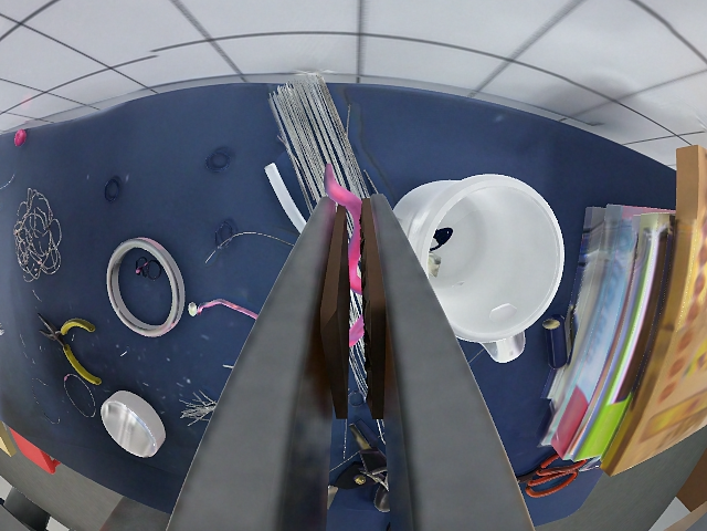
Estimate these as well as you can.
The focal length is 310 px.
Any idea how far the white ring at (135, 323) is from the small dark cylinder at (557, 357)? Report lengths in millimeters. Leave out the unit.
398
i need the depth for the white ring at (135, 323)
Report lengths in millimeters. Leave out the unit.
244
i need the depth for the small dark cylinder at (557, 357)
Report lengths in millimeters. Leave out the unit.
244
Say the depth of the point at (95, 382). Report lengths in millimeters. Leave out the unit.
258
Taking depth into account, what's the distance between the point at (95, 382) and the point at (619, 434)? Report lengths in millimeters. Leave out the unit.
533
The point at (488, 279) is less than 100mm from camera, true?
No
